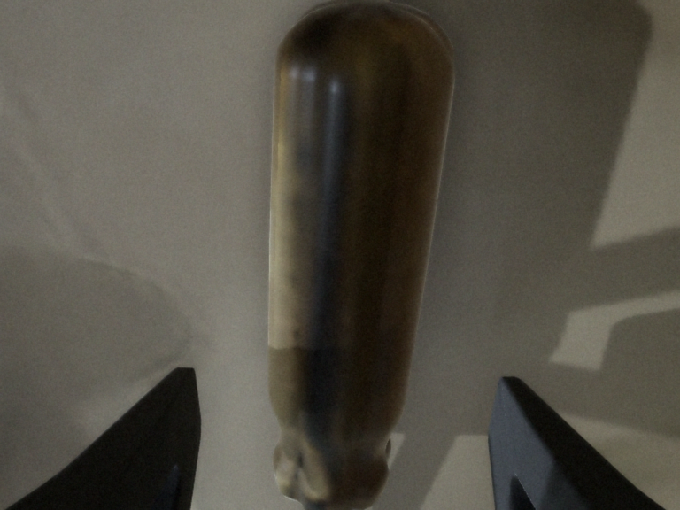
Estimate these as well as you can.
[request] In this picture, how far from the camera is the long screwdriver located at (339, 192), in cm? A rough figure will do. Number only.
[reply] 8
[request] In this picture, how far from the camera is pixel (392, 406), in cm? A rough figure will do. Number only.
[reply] 10
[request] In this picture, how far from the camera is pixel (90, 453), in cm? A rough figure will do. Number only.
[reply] 8
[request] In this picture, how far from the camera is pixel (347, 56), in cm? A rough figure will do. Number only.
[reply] 7
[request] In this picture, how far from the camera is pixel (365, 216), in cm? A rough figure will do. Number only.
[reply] 8
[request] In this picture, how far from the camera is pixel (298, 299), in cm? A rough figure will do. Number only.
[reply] 9
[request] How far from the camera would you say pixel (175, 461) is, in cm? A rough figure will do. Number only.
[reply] 10
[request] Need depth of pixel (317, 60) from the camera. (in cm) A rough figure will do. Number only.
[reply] 8
